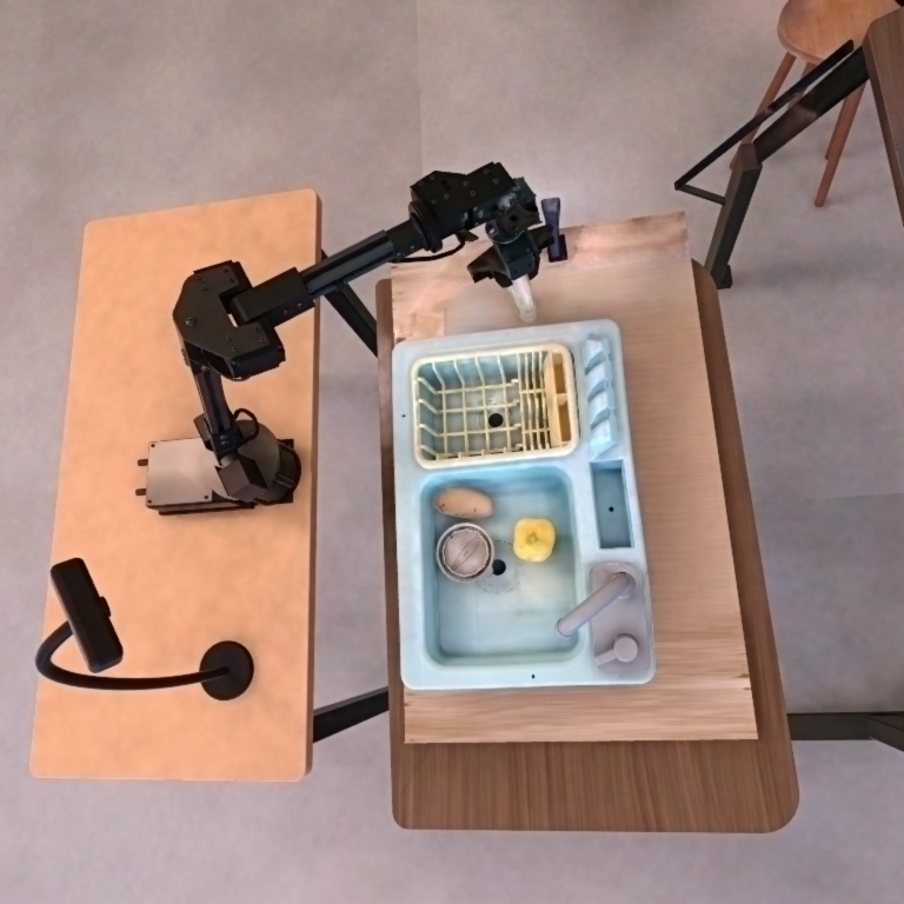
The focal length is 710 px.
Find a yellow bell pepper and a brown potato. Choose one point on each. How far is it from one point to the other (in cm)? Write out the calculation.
Yellow bell pepper: at (538, 537), depth ≈ 75.6 cm
Brown potato: at (459, 504), depth ≈ 81.1 cm
Offset across the image ≈ 8.8 cm
Depth offset = 81.1 - 75.6 = 5.5 cm
Total distance = √(offset across the image² + depth offset²) = √(8.8² + 5.5²) = 10.4 cm
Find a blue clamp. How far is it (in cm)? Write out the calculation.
Location: (554, 203)
Opposite edges: (549, 197), (558, 261)
Size in the image = √((558 - 549)² + (261 - 197)²) = 65 px
Actual size ≈ 7.8 cm
Depth = focal length × actual size / size in the image = 710 × 7.8 / 65 = 85.2 cm
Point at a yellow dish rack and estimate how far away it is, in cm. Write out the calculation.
Location: (563, 425)
Opposite edges: (413, 414), (575, 397)
Size in the image = √((575 - 413)² + (414 - 397)²) = 163 px
Actual size ≈ 18.3 cm
Depth = focal length × actual size / size in the image = 710 × 18.3 / 163 = 79.7 cm
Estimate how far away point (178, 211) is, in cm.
107.5
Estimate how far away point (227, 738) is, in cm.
88.1
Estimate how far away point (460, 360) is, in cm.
82.9
